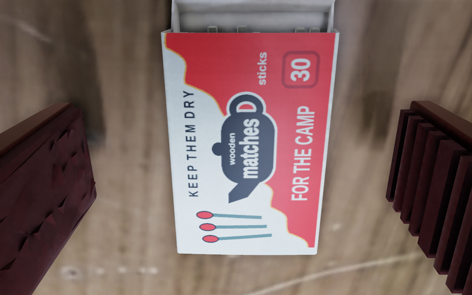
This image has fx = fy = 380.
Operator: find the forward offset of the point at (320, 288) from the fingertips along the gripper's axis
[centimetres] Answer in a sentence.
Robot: I'd say 1.6 cm.
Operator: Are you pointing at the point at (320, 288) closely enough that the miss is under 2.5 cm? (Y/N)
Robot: N.
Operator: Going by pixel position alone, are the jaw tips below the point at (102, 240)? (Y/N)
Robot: N.
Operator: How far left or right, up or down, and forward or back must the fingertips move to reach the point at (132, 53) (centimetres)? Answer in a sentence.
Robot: It's 2.5 cm left, 1.8 cm up and 1.6 cm forward.
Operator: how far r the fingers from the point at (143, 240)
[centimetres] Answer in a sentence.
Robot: The gap is 4.7 cm.
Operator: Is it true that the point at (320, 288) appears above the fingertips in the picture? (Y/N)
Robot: N.
